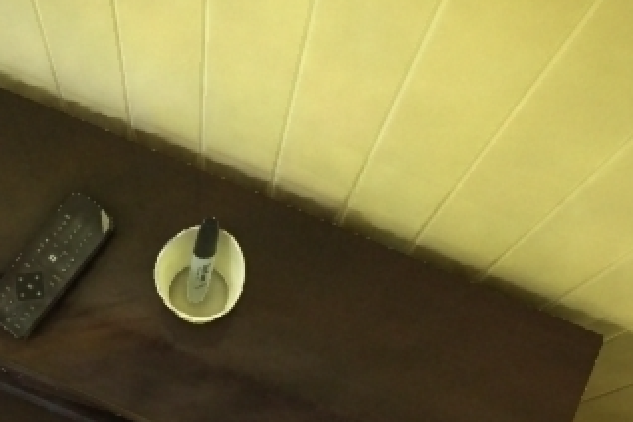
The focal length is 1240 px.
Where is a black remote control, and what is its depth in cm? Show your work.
Position in the image: (22, 301)
Opposite edges: (0, 325), (97, 205)
Size in the image = sqrt((97 - 0)**2 + (325 - 205)**2) = 154 px
True size ~ 15.9 cm
Distance = focal length * true size / size in the image = 1240 * 15.9 / 154 = 128.0 cm
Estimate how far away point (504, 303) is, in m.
1.300
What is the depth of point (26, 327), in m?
1.255
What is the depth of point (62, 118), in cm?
131.0
